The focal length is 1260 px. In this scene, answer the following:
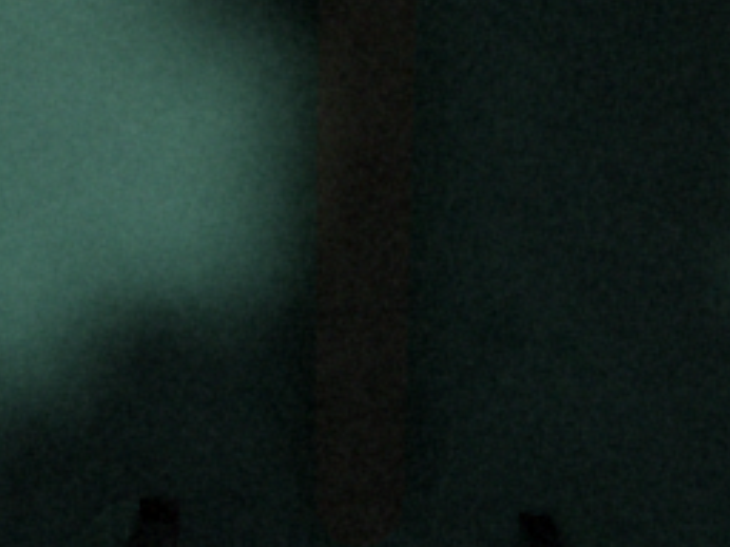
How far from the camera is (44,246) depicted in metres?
0.133

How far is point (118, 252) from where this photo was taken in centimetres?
13.3

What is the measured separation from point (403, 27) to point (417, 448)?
4.7cm

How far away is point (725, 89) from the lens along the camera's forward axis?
0.424 ft

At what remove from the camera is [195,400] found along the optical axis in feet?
0.454

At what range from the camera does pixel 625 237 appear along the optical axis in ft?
0.439

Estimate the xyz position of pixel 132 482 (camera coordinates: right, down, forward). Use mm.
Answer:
(-26, 23, 141)

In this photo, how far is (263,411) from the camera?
5.47 inches

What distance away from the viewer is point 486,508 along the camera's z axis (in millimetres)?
143

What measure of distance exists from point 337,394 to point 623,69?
0.045m

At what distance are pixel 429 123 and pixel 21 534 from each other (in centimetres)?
6.6

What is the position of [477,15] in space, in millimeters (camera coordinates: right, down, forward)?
(11, -26, 127)

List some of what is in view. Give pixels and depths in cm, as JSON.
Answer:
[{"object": "popsicle stick", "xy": [360, 12], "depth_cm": 12.4}]

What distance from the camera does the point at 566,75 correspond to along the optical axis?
12.9 cm

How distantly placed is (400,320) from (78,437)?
38mm
